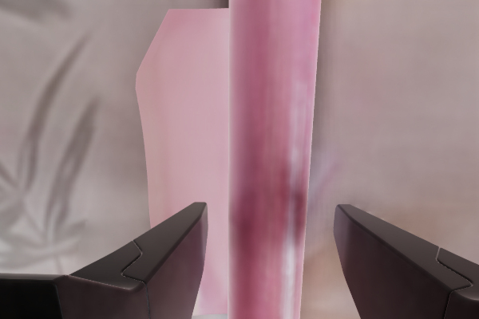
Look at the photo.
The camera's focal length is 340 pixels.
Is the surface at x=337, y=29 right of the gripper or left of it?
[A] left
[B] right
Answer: [B]
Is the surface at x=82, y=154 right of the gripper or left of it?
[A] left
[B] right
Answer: [A]
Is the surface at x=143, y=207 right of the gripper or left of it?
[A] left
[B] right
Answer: [A]
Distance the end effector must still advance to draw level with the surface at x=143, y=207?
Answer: 13 millimeters
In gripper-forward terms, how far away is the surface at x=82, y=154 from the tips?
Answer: 14 millimeters
